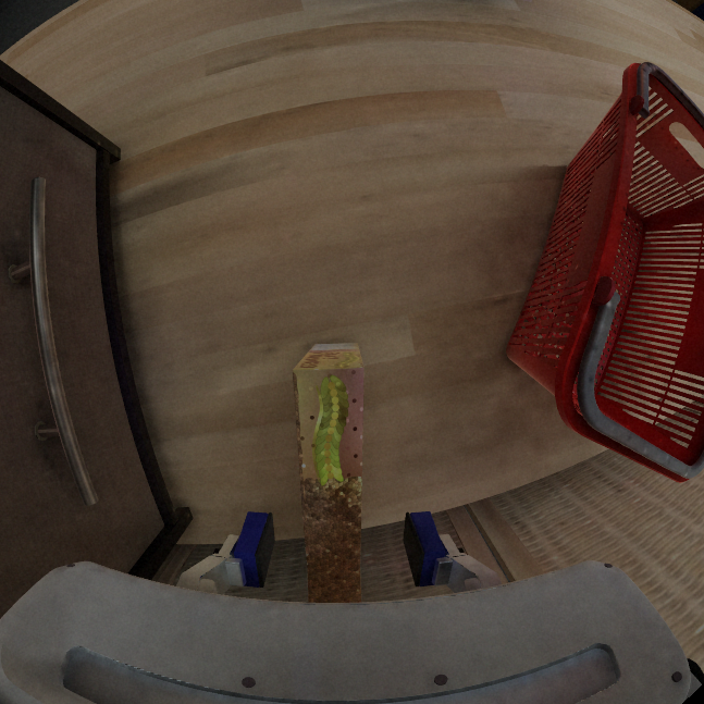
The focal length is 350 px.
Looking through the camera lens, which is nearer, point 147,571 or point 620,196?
point 620,196

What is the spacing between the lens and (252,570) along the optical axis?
121 mm

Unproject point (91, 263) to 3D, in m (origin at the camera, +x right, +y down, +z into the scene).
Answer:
(-0.206, -0.067, 0.218)

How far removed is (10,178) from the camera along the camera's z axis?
0.401 ft

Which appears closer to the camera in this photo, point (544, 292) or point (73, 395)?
point (73, 395)

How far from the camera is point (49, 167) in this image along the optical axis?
15.9 cm

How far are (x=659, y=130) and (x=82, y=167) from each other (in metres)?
0.49

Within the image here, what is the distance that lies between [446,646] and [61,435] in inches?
7.81

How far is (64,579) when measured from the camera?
70 mm

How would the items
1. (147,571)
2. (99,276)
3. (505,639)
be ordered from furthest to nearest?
(99,276) → (147,571) → (505,639)

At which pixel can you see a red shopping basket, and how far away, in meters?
(594, 247), 0.176 meters

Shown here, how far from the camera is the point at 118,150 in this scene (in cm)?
24.7

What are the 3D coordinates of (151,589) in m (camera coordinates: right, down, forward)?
(-0.062, 0.077, 0.082)

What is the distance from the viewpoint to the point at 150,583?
3.32 inches

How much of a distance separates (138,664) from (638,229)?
49.3 cm

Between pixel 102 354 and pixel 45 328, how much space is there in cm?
9.3

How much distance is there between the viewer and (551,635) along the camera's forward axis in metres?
0.07

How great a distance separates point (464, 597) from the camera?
0.288 feet
